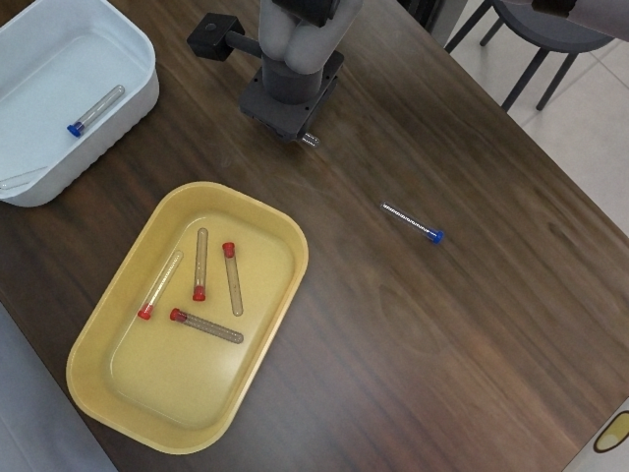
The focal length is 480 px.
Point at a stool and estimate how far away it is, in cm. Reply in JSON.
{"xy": [538, 26], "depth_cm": 97.1}
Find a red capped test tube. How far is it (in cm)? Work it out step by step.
Position in the image: (153, 301)
Edge pixels: (145, 312), (180, 250)
Span in the image = sqrt((180 - 145)^2 + (312 - 250)^2) = 71 px
Physical span ≈ 7.4 cm
Distance from the camera = focal length * physical span / span in the image = 480 * 7.4 / 71 = 50.0 cm
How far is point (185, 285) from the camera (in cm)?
52.2
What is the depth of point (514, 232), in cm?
56.3
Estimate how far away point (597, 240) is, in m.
0.566
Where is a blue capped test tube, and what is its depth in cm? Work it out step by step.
Position in the image: (405, 217)
Edge pixels: (379, 202), (436, 236)
Span in the image = sqrt((436 - 379)^2 + (236 - 202)^2) = 66 px
Physical span ≈ 7.5 cm
Distance from the camera = focal length * physical span / span in the image = 480 * 7.5 / 66 = 54.5 cm
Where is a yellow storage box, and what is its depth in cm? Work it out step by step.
Position in the image: (112, 358)
Edge pixels: (126, 435), (246, 195)
Span in the image = sqrt((246 - 126)^2 + (435 - 195)^2) = 268 px
Physical span ≈ 25.1 cm
Distance from the camera = focal length * physical span / span in the image = 480 * 25.1 / 268 = 45.0 cm
